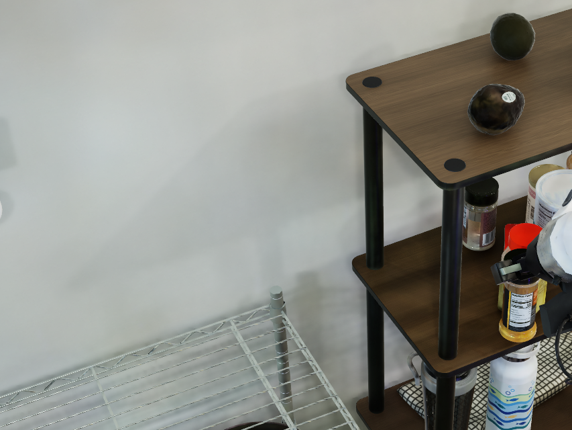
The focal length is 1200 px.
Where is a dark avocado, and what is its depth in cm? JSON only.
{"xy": [500, 105], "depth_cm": 156.8}
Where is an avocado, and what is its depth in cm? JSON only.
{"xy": [506, 31], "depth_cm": 171.6}
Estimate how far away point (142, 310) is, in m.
1.971
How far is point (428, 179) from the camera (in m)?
2.095
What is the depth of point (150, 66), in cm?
172.7
